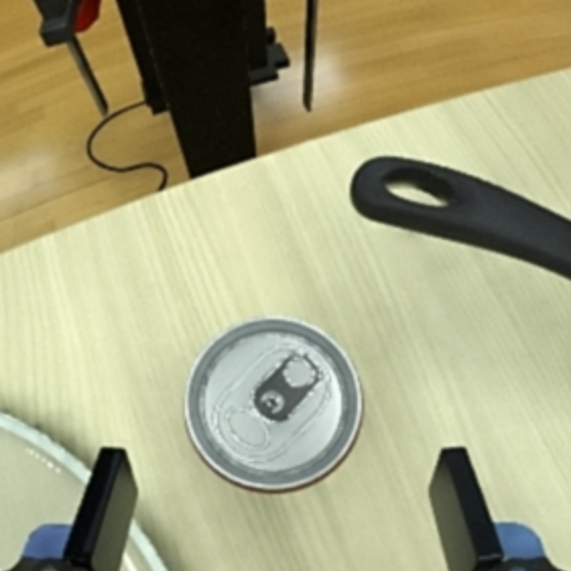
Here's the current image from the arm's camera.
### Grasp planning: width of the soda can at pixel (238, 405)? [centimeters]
5.3 centimeters

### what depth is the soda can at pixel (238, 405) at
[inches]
5.6 inches

